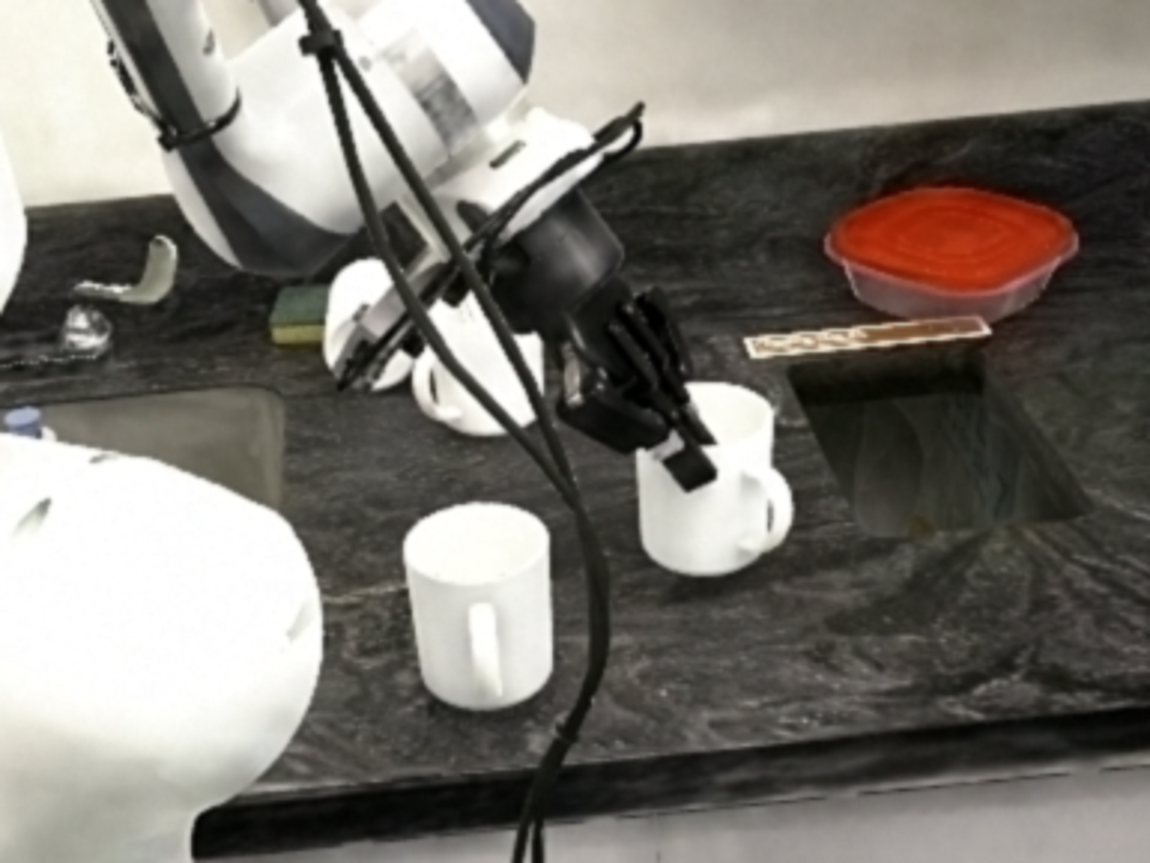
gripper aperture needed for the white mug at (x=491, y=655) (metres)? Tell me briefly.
Roughly 0.07 meters.
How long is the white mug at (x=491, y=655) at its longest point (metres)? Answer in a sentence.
I'd put the white mug at (x=491, y=655) at 0.11 meters.
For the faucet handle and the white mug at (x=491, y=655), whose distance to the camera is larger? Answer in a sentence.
The more distant is the faucet handle.
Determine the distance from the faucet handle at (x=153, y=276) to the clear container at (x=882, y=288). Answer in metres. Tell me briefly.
Estimated: 0.54 meters.
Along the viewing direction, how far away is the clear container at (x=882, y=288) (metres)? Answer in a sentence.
The depth is 1.32 meters.
